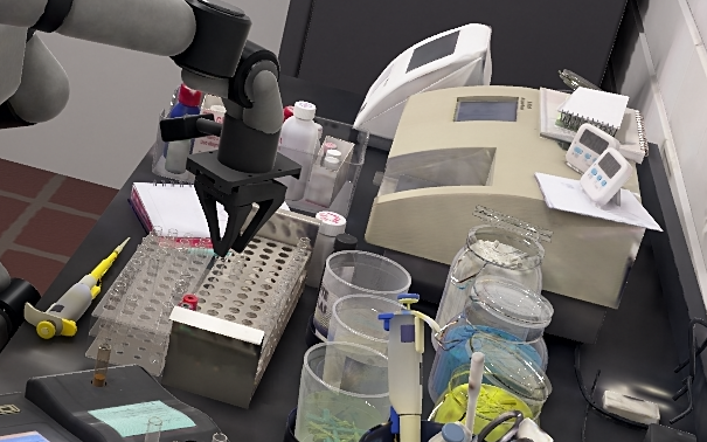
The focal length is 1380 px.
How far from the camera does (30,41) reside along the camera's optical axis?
163.2 centimetres

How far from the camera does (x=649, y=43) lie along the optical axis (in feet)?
9.48

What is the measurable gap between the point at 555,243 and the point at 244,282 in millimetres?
385

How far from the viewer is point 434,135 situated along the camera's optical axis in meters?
1.88

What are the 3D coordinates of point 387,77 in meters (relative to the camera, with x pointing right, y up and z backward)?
(0.055, 0.234, -2.266)

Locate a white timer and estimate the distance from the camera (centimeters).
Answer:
(603,178), 167.1 centimeters

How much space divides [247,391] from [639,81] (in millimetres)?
1682

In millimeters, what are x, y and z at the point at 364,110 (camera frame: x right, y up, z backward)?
(17, 177, -2219)

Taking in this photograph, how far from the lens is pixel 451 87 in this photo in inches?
84.80

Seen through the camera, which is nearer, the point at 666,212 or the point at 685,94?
the point at 666,212

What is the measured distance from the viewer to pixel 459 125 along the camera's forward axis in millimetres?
1899

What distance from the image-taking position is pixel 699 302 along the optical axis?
1.82m

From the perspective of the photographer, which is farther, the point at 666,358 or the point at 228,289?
the point at 666,358

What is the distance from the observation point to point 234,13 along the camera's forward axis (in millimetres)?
1219

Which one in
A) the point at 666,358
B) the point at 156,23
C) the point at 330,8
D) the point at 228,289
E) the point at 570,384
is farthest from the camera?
the point at 330,8

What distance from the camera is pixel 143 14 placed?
1.17 metres

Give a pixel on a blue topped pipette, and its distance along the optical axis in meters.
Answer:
(409, 382), 1.211 meters

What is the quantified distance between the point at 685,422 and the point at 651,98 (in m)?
1.17

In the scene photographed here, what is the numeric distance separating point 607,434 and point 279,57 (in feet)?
5.75
